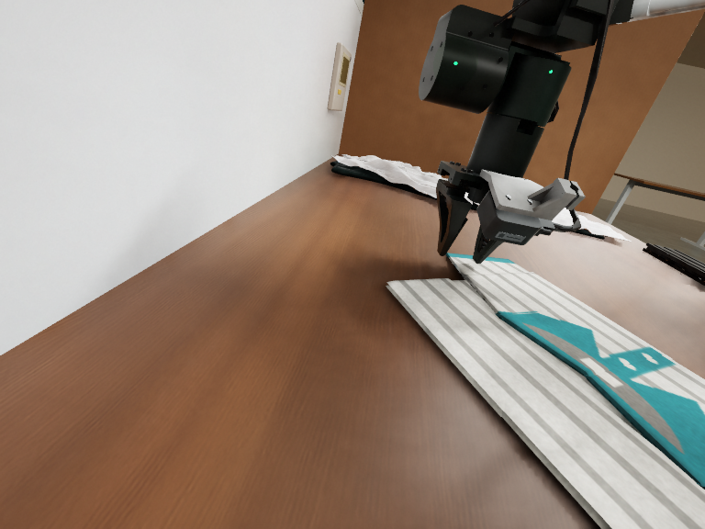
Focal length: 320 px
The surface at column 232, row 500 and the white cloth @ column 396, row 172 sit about 26.8 in from each other.
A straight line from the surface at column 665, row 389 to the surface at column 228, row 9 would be 18.8 in long.
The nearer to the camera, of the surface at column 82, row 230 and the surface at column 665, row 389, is the surface at column 82, row 230.
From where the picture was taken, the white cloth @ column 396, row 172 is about 28.3 in away.
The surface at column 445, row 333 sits 9.8 in from the camera.
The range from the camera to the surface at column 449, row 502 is 5.8 in.
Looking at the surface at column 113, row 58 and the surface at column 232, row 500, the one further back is the surface at column 113, row 58.
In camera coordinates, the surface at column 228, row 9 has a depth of 11.3 in.
